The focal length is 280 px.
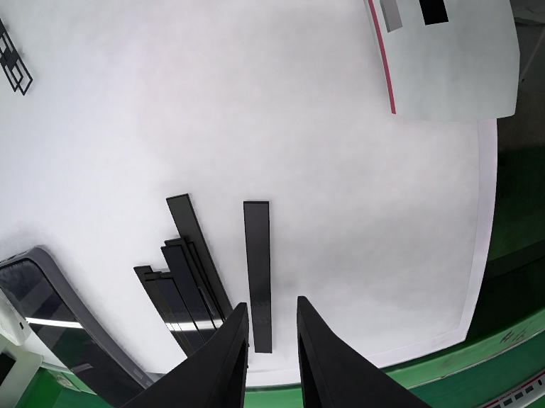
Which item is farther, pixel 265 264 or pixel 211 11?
pixel 265 264

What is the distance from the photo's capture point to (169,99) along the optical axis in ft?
0.272

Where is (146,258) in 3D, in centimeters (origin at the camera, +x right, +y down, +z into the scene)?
(-5.5, 2.4, 11.0)

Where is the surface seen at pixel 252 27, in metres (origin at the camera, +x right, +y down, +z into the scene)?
(-0.006, -0.055, 0.073)

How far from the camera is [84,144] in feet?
0.295

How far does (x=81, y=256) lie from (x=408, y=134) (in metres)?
0.153

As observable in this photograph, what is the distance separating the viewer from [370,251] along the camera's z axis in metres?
0.103

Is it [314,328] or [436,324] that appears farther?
[436,324]

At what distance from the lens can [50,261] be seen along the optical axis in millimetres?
111

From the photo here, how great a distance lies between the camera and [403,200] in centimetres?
9.4

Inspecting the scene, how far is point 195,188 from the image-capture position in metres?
0.096

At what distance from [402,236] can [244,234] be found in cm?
6.2

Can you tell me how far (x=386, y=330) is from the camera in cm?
12.3

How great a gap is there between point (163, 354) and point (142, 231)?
0.088m

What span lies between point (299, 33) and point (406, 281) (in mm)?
107

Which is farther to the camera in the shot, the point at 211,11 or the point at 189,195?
the point at 189,195

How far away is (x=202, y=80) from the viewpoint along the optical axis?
80 millimetres

